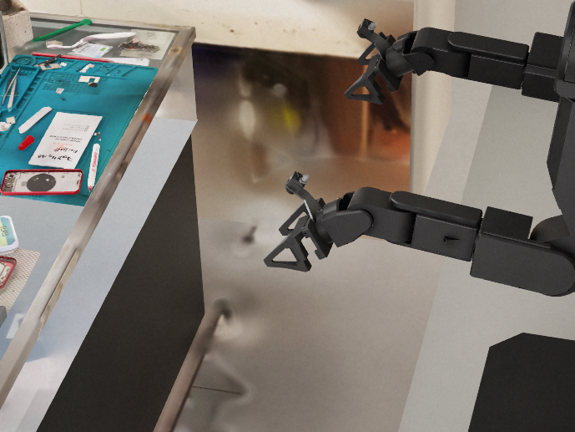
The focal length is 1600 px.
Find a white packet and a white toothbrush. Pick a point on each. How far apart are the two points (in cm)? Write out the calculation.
White packet: pixel (74, 135), depth ≈ 304.0 cm
White toothbrush: pixel (115, 36), depth ≈ 331.8 cm
Offset across the image ≈ 22.8 cm
Depth offset = 331.8 - 304.0 = 27.8 cm
Straight-line distance = √(offset across the image² + depth offset²) = √(22.8² + 27.8²) = 36.0 cm
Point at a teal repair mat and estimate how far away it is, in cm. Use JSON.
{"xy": [113, 105], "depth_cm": 312.9}
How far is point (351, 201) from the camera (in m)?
2.591
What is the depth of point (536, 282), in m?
2.522
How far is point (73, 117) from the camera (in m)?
3.090
